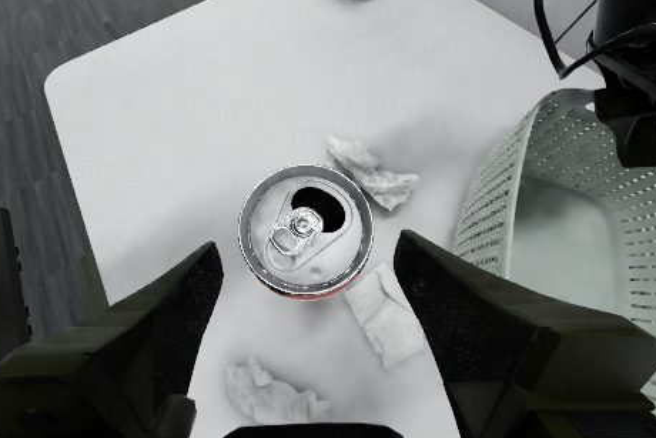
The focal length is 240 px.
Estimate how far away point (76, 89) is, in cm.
34.5
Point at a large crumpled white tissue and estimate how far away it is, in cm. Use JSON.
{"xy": [243, 381], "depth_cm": 18.6}
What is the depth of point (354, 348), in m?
0.206
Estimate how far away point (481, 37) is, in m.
0.333
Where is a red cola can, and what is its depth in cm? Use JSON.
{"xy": [327, 220], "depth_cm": 11.4}
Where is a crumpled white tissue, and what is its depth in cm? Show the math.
Pixel: (362, 171)
Opposite edges: (328, 149), (407, 195)
Apparent size = sqrt((407 - 328)^2 + (195 - 149)^2) = 91 px
Physical size: about 9.8 cm
Distance from the camera = focal length * physical size / apparent size = 240 * 9.8 / 91 = 25.8 cm
